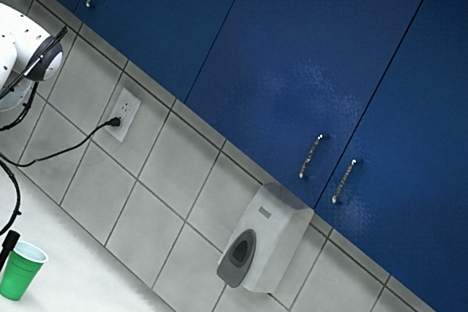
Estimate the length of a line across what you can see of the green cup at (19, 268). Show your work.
Actual size ~ 13.9 cm
Endpoints: (1, 295), (35, 246)
Apparent size = sqrt((35 - 1)**2 + (295 - 246)**2) = 60 px
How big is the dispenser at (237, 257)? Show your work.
Actual size ~ 14.9 cm
Endpoints: (225, 284), (252, 229)
Apparent size = sqrt((252 - 225)**2 + (284 - 229)**2) = 61 px
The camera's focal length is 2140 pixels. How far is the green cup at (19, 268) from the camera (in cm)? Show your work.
Depth = focal length * actual size / apparent size = 2140 * 13.9 / 60 = 495.8 cm
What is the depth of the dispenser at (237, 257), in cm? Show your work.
Depth = focal length * actual size / apparent size = 2140 * 14.9 / 61 = 522.7 cm
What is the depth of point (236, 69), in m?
4.69
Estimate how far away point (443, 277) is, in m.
4.28
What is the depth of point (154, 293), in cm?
533.3
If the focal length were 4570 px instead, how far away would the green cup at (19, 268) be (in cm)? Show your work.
Depth = focal length * actual size / apparent size = 4570 * 13.9 / 60 = 1058.7 cm
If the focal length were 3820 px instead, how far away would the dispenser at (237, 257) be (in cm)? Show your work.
Depth = focal length * actual size / apparent size = 3820 * 14.9 / 61 = 933.1 cm
